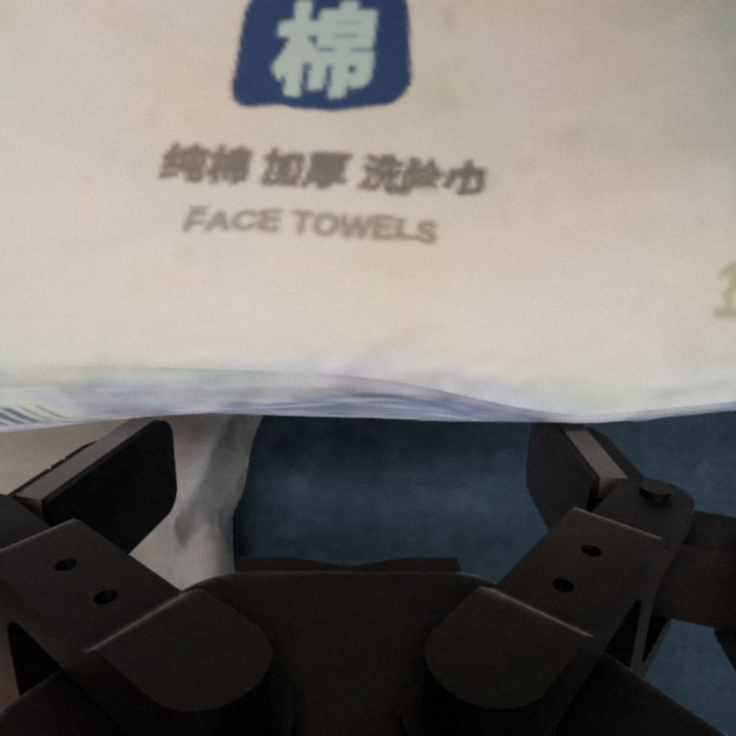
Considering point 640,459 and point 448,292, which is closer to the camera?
point 448,292

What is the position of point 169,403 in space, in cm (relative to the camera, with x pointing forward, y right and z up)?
(12.7, -4.0, -0.7)

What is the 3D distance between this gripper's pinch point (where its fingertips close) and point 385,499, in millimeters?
162

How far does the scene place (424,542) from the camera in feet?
1.008

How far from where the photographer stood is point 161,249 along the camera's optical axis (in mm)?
118

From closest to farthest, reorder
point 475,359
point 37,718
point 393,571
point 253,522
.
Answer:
point 37,718, point 393,571, point 475,359, point 253,522

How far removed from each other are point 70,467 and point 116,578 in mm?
45

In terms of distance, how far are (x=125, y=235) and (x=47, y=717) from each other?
0.082 metres

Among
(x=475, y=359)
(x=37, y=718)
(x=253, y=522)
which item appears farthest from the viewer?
(x=253, y=522)

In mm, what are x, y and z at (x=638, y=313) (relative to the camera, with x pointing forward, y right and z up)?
(119, 51, 10)

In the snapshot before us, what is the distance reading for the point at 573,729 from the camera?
0.063m

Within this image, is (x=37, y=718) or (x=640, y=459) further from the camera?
(x=640, y=459)

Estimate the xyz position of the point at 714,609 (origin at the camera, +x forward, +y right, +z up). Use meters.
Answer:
(0.102, 0.055, -0.039)

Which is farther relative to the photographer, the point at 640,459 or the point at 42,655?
the point at 640,459

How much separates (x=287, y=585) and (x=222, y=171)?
7.7 cm

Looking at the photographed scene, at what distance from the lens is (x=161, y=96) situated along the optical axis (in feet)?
0.399

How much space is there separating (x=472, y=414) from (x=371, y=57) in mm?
76

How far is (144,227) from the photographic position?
0.119m

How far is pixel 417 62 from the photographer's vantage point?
0.124 m

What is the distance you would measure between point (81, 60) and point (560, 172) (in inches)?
3.69

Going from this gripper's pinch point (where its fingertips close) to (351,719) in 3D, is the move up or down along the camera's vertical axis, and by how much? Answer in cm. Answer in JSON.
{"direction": "down", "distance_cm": 1.9}

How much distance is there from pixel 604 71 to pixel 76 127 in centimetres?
10.2

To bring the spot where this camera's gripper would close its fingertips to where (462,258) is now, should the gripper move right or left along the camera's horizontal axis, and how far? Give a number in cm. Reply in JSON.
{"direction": "right", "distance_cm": 2.2}

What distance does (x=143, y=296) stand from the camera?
117 millimetres

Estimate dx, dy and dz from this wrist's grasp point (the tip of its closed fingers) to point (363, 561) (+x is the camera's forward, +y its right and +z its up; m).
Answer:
(0.151, 0.002, -0.077)

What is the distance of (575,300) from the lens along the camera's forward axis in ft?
0.392

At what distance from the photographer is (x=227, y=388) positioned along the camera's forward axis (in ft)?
0.390
